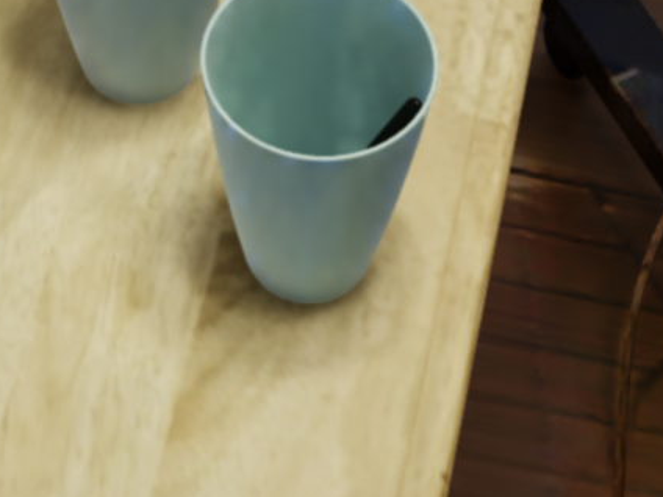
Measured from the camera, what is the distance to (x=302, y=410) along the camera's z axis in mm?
941

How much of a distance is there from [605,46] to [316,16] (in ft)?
3.775

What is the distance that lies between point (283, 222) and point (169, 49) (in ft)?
0.384

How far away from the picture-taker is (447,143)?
1.015 meters

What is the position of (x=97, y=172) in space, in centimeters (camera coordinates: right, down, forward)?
(-9.7, -3.2, 99.8)

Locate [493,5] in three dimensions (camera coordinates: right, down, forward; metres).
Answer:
(0.071, -0.107, 1.057)

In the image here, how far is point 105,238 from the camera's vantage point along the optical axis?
0.981 m

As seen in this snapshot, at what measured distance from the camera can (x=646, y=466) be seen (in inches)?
76.99

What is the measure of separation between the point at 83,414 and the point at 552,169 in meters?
1.219

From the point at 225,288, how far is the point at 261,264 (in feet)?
0.101

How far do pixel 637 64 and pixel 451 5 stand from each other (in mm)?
996

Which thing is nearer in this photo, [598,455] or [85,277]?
[85,277]

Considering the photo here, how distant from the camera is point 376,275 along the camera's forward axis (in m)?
0.977

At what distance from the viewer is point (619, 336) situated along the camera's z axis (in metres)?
2.021

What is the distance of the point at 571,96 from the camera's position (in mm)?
2156

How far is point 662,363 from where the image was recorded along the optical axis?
2.009 m

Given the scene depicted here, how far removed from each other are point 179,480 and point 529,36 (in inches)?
10.61

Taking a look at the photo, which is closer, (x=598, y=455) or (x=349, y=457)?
(x=349, y=457)

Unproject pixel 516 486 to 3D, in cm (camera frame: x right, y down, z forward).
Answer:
(15.0, 19.2, 193.9)

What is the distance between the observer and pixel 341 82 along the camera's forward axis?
94.2 centimetres
